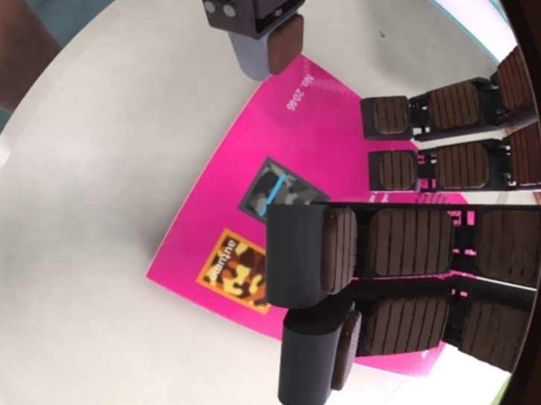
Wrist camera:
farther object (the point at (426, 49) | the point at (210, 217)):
The point at (426, 49).
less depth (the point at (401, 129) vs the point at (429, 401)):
The point at (401, 129).
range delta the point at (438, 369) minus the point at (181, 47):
6.0 cm.
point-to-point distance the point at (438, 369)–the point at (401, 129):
27.3 cm.
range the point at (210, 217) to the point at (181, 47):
11.9 cm.
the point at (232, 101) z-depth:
15.6 cm.
